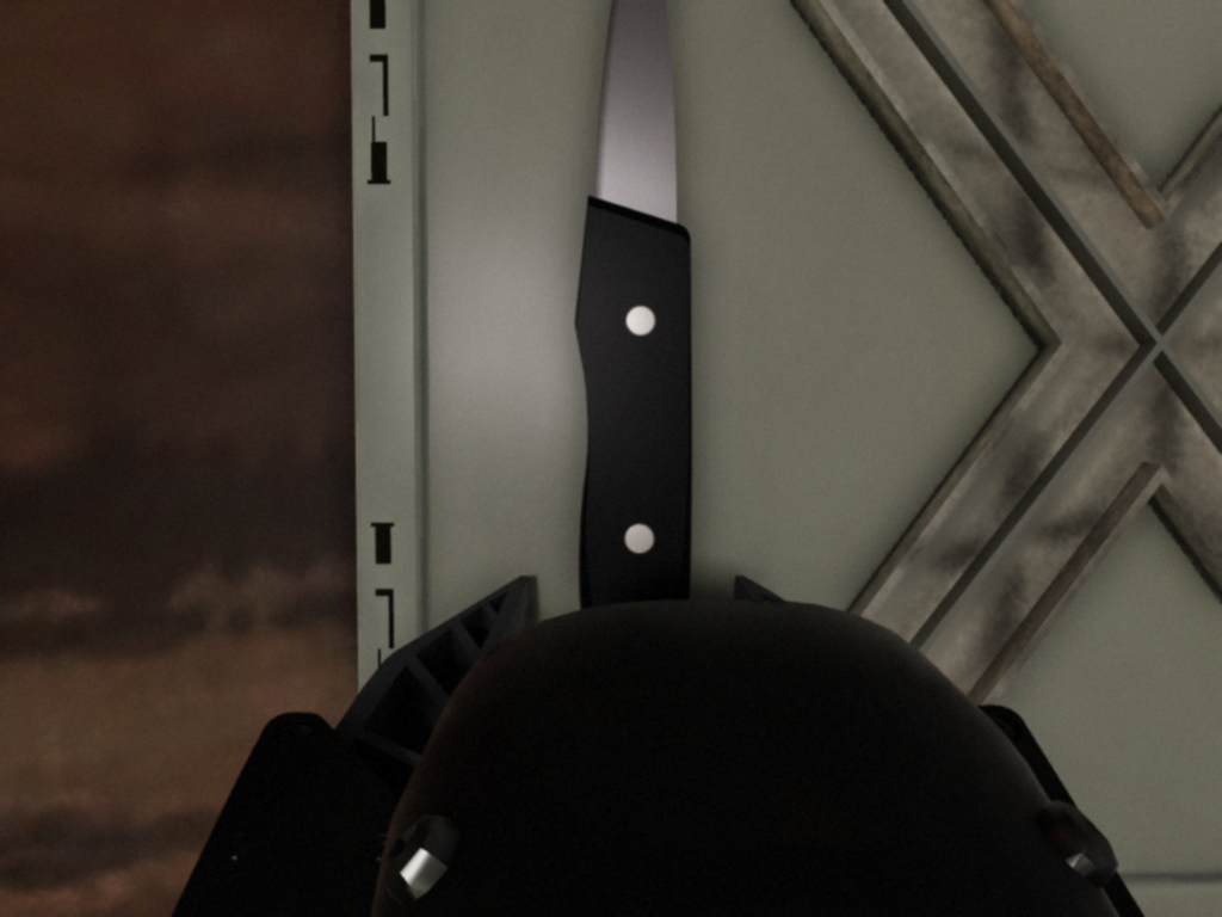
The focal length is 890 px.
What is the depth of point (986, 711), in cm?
11.2
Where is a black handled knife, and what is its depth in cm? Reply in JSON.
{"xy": [630, 171], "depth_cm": 17.2}
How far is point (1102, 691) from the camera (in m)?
0.18
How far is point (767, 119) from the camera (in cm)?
17.9
